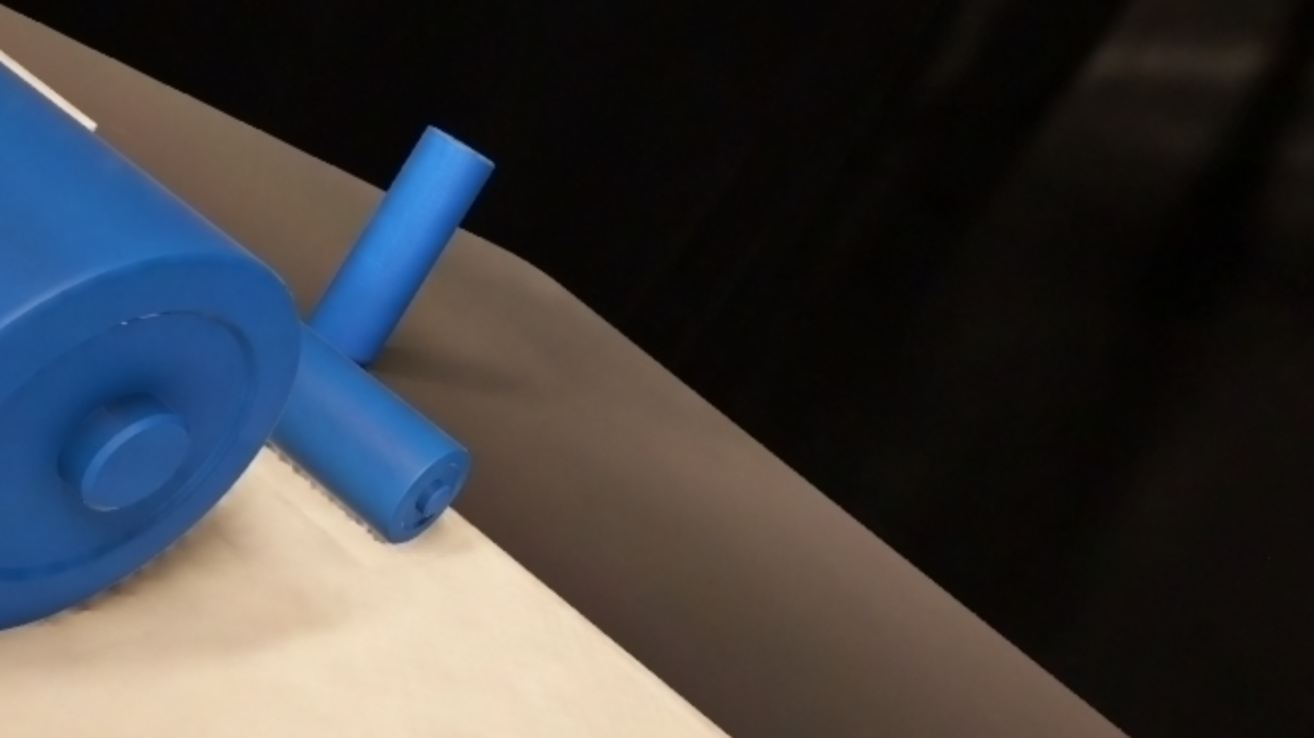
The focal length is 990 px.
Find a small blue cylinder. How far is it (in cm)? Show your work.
Location: (370, 313)
Edge pixels: (365, 226), (431, 267)
Span in pixels = √((431 − 365)² + (267 − 226)²) = 78 px
Physical span ≈ 1.5 cm
Depth = focal length × physical span / span in pixels = 990 × 1.5 / 78 = 19.0 cm
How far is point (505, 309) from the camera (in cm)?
36.5
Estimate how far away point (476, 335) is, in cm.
29.6
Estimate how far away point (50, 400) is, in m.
0.07
